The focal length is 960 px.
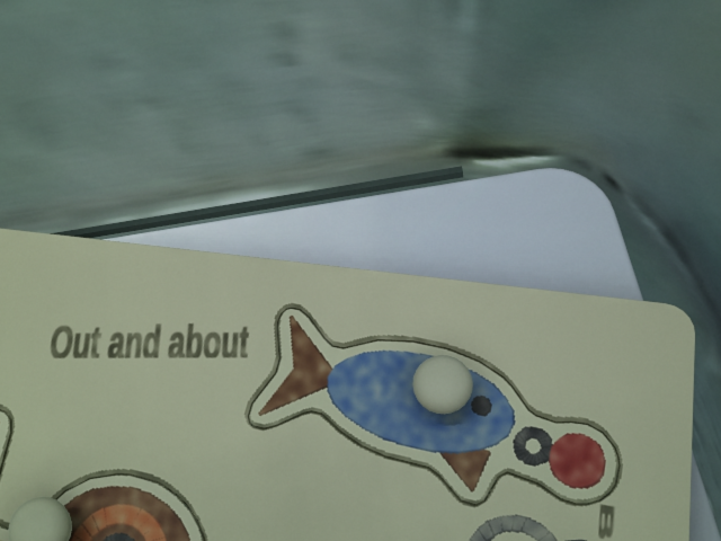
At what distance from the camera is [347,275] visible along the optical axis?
0.663ft

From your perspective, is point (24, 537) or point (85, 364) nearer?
point (24, 537)

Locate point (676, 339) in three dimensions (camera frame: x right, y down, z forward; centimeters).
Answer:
(6.3, 1.4, 19.3)

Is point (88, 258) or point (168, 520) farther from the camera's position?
point (88, 258)

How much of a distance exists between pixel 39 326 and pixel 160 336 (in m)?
0.03

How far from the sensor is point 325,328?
198 mm

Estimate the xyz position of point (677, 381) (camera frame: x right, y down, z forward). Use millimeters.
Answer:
(62, 22, 190)

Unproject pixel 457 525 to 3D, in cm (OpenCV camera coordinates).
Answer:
(1.8, 4.8, 18.1)

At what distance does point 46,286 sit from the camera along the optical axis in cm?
20.4

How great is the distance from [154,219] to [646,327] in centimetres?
10.9

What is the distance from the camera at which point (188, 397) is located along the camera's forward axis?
0.633ft

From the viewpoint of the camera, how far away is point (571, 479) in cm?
18.3

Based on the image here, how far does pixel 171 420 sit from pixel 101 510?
0.02 m

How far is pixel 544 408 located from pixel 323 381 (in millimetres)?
44

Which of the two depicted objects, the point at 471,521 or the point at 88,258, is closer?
the point at 471,521

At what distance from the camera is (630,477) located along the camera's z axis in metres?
0.18

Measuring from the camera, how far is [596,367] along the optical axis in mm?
192

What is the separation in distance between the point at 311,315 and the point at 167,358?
0.03 meters

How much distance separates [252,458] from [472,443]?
43 mm

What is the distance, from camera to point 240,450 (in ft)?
0.62

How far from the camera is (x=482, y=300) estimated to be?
199 mm
